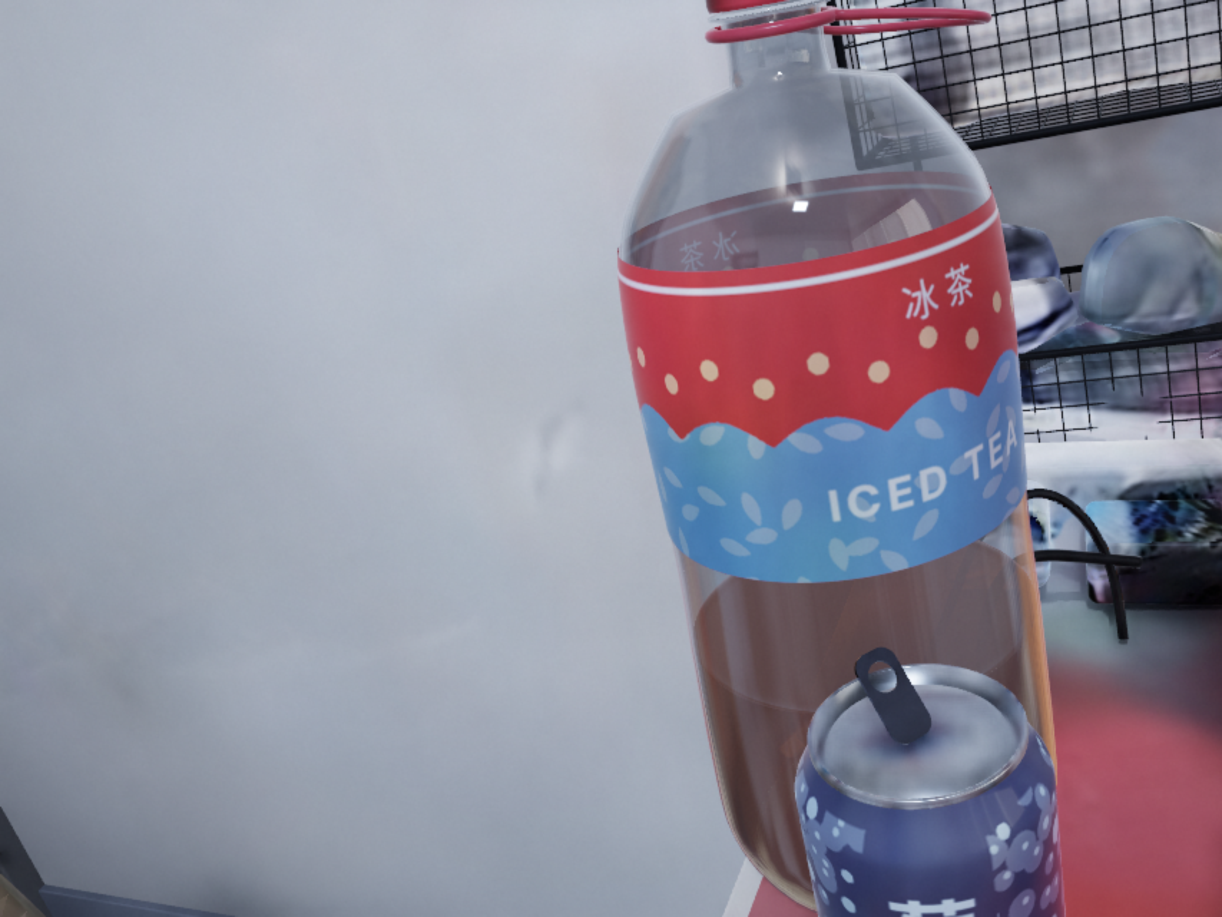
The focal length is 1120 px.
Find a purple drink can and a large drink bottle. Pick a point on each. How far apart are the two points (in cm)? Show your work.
Purple drink can: pixel (964, 801), depth ≈ 25.3 cm
Large drink bottle: pixel (828, 225), depth ≈ 26.7 cm
Difference across the image ≈ 13.6 cm
Depth difference = 26.7 - 25.3 = 1.4 cm
Distance = sqrt(difference across the image^2 + depth difference^2) = sqrt(13.6^2 + 1.4^2) = 13.7 cm
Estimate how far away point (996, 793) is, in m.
0.255
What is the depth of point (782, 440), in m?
0.284
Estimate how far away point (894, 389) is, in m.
0.279
